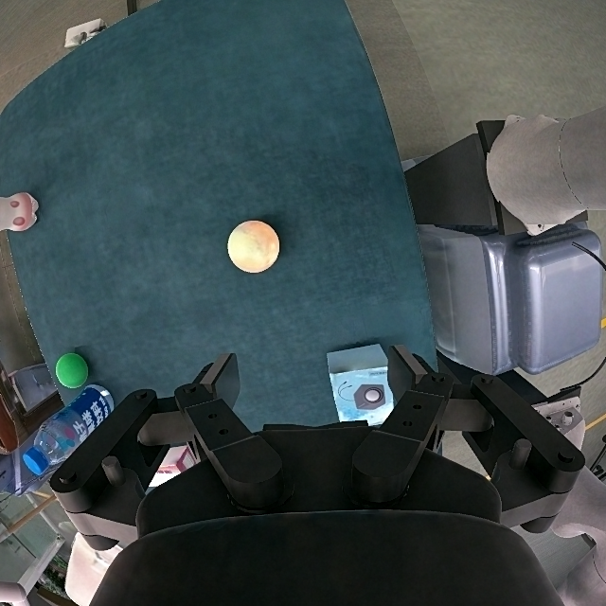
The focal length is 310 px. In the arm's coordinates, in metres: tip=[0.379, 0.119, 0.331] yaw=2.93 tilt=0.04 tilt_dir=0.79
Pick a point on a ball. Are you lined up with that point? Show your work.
Ball: pixel (254, 256)
Spot straight below the gripper: (312, 278)
Offset right in the picture: about -0.065 m
Offset up in the picture: about 0.039 m
Picture right, in the arm's axes = (cos(yaw), sin(yaw)) = (cos(2.93), sin(2.93)) = (-0.978, 0.210)
Picture up, in the arm's axes = (-sin(yaw), cos(yaw)) = (-0.210, -0.978)
Move = offset right * picture right + offset up * picture up = -0.065 * (-0.978, 0.210) + 0.039 * (-0.210, -0.978) = (0.055, -0.052) m
Target = tip + move = (0.379, 0.119) + (0.055, -0.052) = (0.434, 0.067) m
Length of the move = sqrt(0.055^2 + (-0.052)^2) = 0.076 m
Lined up (within 0.02 m)? 0.076 >= 0.02, so no
